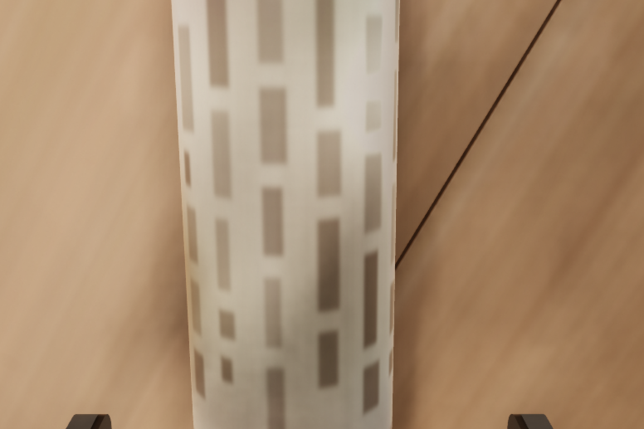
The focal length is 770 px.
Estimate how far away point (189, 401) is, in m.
0.217
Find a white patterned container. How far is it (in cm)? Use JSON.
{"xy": [309, 24], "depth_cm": 14.4}
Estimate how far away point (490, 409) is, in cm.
21.8
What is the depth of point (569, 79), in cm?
19.5
